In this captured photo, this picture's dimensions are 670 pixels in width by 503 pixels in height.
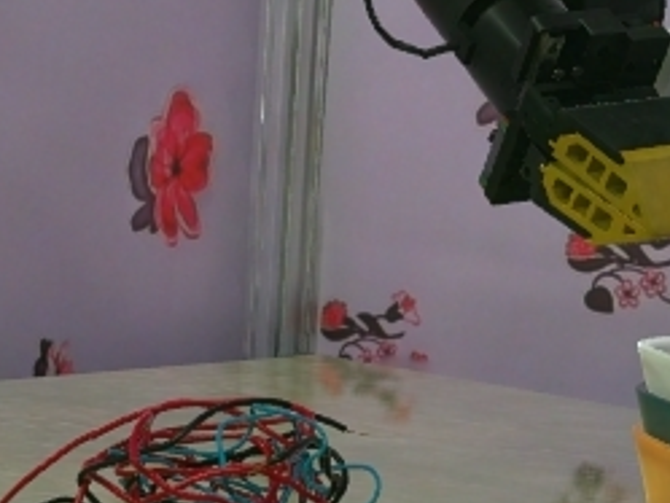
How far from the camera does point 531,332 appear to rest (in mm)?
1325

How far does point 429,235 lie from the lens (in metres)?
1.387

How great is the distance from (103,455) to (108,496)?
0.097m

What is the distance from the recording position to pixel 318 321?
1461 mm

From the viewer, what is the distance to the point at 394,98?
141.0 centimetres

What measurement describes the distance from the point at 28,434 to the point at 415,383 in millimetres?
372

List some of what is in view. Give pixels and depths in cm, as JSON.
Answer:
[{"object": "red cable", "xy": [146, 420], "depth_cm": 71.7}]

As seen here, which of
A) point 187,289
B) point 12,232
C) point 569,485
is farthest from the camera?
point 187,289

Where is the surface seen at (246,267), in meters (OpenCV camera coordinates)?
(-0.072, 0.013, 1.444)

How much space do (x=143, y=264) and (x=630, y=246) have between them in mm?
365

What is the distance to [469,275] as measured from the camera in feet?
4.468

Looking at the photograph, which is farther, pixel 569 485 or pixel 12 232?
pixel 12 232

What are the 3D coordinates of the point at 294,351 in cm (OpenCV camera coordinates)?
(-3.3, 8.1, 145.8)

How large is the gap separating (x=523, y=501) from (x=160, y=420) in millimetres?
253

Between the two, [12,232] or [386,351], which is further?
[386,351]

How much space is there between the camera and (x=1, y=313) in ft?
4.139

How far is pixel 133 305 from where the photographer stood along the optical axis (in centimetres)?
135.5

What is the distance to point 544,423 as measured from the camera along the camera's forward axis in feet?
3.722
